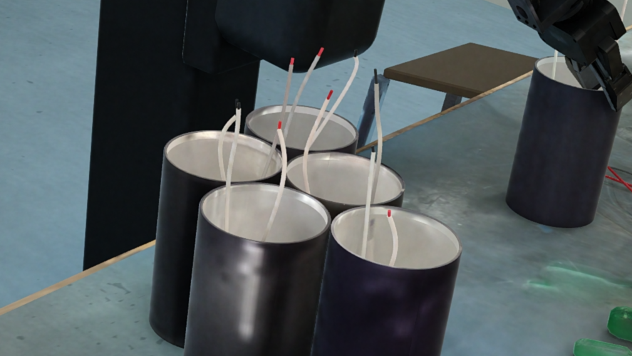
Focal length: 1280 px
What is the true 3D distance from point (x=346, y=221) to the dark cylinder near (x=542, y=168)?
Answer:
roughly 0.45 meters
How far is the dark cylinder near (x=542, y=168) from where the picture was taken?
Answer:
roughly 1.42 meters
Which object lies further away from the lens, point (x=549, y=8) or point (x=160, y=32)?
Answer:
point (x=160, y=32)
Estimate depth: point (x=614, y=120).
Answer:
roughly 1.40 meters
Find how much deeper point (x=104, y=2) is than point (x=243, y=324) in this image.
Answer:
roughly 0.70 meters
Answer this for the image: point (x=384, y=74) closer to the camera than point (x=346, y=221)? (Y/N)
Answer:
N
